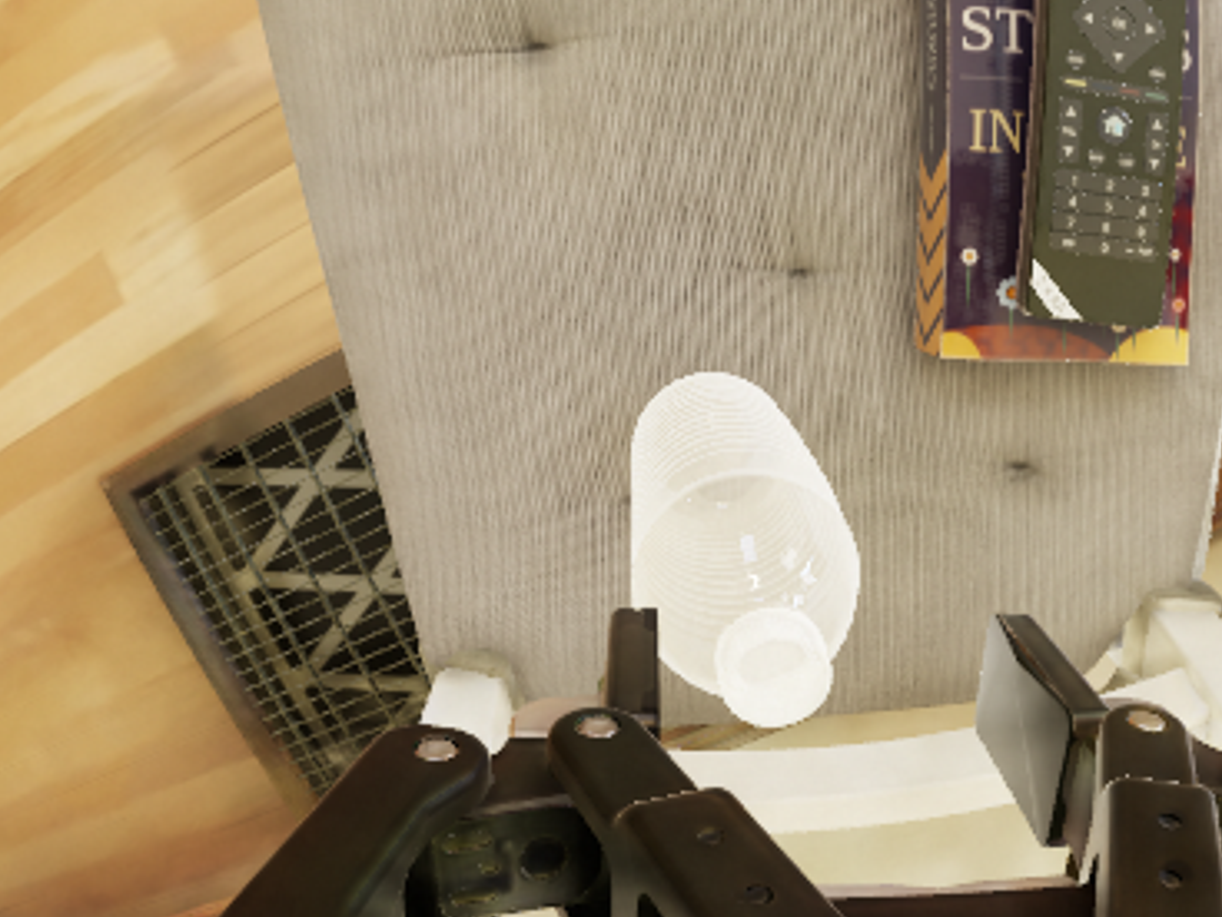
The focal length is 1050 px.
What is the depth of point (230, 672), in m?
0.986
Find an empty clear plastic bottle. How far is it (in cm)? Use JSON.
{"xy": [755, 506], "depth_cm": 26.8}
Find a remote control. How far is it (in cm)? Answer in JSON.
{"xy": [1084, 78], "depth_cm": 32.6}
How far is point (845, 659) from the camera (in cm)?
45.3
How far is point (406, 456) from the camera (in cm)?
42.8
